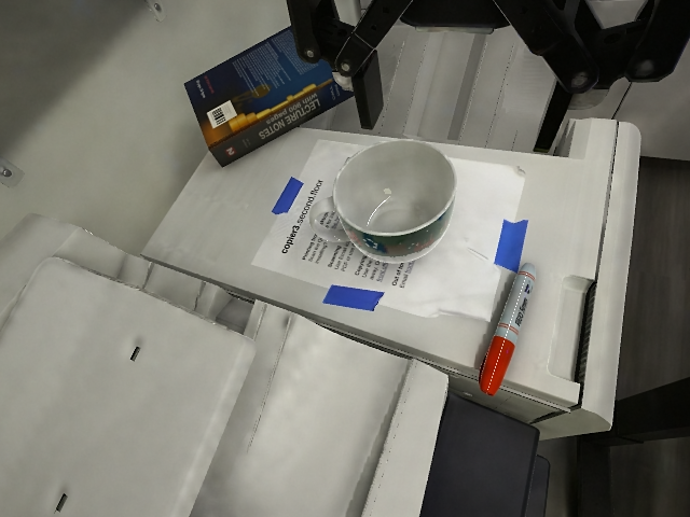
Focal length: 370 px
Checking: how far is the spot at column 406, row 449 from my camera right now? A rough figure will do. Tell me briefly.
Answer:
Around 28 cm.
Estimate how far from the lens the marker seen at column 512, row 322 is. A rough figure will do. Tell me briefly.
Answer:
About 35 cm.
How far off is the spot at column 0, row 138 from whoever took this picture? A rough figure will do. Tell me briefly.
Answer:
The spot at column 0, row 138 sits about 47 cm away.
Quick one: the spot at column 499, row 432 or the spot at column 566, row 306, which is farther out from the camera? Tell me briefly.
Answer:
The spot at column 499, row 432 sits farther back.
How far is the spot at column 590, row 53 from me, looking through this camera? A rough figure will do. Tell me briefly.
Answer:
The depth is 15 cm.
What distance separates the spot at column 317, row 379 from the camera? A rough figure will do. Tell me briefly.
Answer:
The depth is 34 cm.
